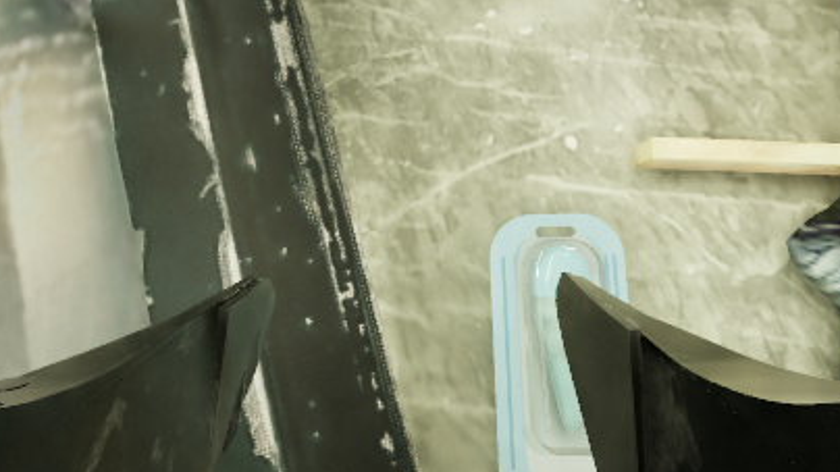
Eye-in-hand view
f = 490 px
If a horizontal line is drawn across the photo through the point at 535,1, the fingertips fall below it.
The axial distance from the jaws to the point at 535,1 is 20.9 cm.
